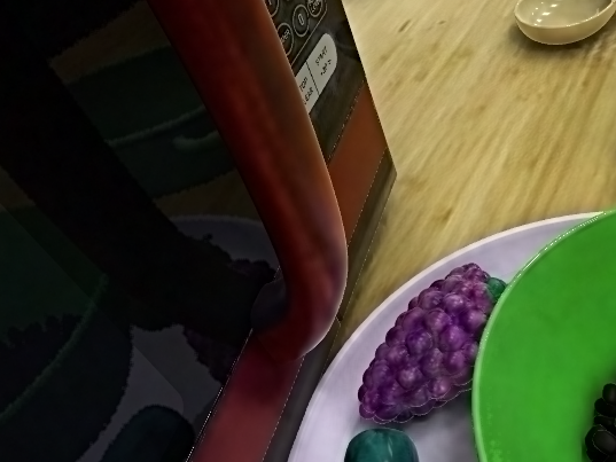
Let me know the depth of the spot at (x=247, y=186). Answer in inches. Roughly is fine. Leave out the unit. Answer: 6
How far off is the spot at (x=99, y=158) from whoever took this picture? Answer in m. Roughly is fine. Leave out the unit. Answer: 0.15
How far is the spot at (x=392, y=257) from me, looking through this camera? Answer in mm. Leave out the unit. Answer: 315
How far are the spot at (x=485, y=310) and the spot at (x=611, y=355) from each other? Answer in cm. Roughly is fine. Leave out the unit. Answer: 5
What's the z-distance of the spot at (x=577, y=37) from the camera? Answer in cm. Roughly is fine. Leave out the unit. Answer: 39
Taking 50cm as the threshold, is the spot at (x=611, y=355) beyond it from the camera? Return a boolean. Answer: False
